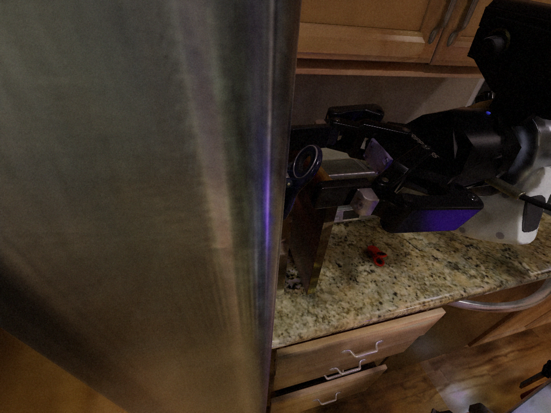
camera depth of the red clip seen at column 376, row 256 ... 0.685 metres
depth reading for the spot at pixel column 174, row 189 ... 0.070 metres
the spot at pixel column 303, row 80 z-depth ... 0.791 metres
